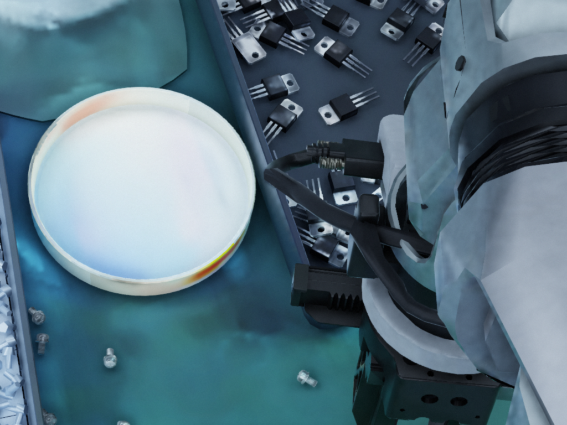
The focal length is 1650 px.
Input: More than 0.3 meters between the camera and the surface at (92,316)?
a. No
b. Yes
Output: b.
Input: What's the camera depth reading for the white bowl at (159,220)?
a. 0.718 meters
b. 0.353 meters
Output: a.
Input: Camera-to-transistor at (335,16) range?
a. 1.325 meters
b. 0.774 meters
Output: b.
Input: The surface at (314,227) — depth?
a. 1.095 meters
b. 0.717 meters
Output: b.
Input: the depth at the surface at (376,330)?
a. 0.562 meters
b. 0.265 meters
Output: a.
